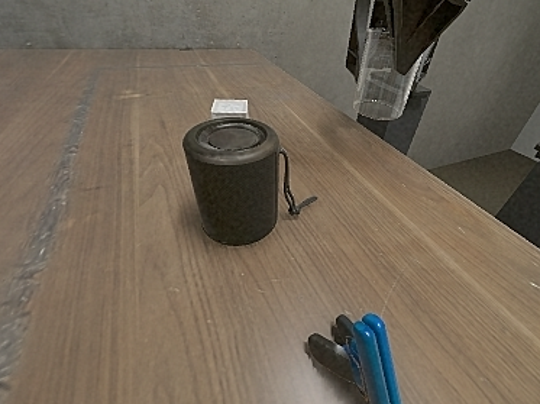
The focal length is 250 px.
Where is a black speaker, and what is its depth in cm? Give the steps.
Pixel: (239, 215)
Edges: (202, 121), (271, 231)
Size in pixels = √((271 − 202)² + (231 − 121)²) = 130 px
Physical size ≈ 12.2 cm
Distance = focal length × physical size / size in pixels = 250 × 12.2 / 130 = 23.5 cm
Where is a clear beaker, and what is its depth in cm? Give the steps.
Pixel: (388, 103)
Edges: (360, 70), (413, 80)
Size in pixels = √((413 − 360)² + (80 − 70)²) = 54 px
Physical size ≈ 6.6 cm
Distance = focal length × physical size / size in pixels = 250 × 6.6 / 54 = 30.6 cm
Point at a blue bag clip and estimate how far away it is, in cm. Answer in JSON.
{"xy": [374, 372], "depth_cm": 13.1}
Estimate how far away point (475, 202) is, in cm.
177.1
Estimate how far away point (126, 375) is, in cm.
16.2
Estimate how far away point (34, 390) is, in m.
0.153
